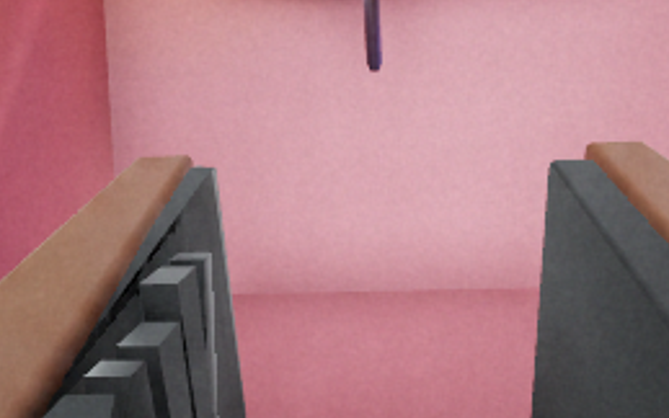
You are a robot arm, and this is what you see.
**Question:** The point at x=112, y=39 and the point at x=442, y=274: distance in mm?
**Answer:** Approx. 67 mm.

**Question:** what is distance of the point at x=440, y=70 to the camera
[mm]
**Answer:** Approx. 132 mm.

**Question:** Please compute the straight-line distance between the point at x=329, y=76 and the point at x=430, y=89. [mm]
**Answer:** Approx. 17 mm.

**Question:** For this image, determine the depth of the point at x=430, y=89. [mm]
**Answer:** Approx. 132 mm.

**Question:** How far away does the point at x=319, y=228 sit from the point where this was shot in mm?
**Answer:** Approx. 135 mm.

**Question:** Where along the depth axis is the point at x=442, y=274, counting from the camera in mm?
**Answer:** Approx. 134 mm.

